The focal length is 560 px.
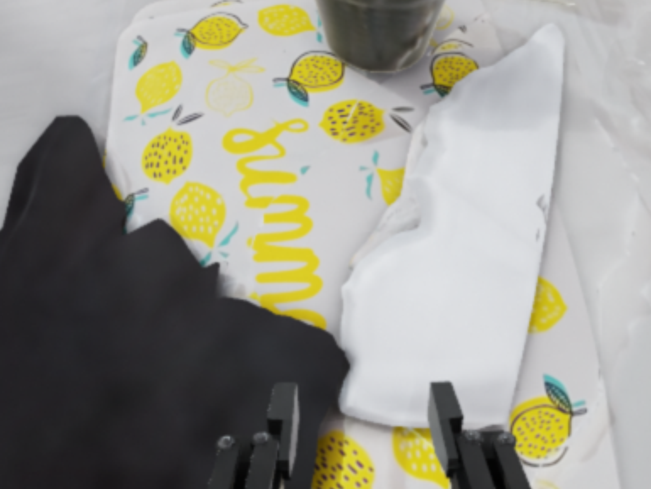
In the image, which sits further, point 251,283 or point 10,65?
point 10,65

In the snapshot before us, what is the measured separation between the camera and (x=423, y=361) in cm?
29.3

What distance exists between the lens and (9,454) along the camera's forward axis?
0.889 feet

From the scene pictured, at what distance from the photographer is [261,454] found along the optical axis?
0.484ft

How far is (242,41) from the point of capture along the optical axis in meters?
0.404

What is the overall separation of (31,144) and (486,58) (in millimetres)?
351

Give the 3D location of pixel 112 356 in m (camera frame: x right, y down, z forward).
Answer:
(-0.122, 0.063, 0.296)

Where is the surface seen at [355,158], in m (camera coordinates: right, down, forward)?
(0.020, -0.057, 0.361)

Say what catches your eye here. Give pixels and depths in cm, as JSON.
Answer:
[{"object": "white shirt", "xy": [479, 229], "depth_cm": 32.5}]

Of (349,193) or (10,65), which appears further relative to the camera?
(10,65)

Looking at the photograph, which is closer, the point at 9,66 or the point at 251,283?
the point at 251,283

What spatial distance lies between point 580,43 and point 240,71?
27.9cm

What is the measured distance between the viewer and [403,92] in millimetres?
383

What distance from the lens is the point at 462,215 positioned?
0.327 metres

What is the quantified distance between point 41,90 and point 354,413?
1.130 feet

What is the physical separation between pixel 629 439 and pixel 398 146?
0.240 meters

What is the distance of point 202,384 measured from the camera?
0.286 m

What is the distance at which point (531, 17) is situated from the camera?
42.2 centimetres
